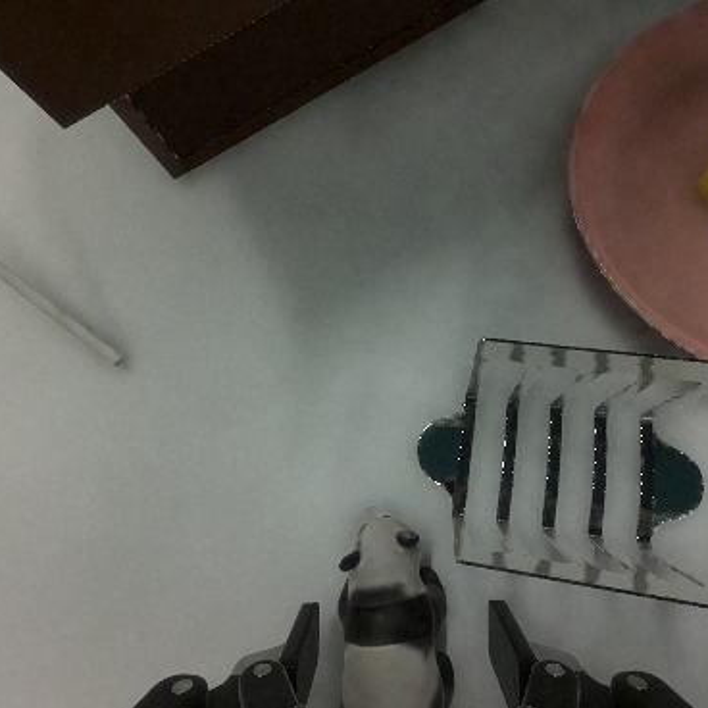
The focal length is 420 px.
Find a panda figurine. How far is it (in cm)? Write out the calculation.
Location: (383, 555)
Opposite edges: (342, 635), (438, 634)
Apparent span = √((438 − 342)² + (635 − 634)²) = 96 px
Real span ≈ 3.4 cm
Distance from the camera = focal length × real span ÷ apparent span = 420 × 3.4 ÷ 96 = 14.9 cm
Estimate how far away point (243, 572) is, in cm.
18.7
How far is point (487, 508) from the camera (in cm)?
18.1
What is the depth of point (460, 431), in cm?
18.5
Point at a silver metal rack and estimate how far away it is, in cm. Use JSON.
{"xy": [682, 478], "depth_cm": 17.0}
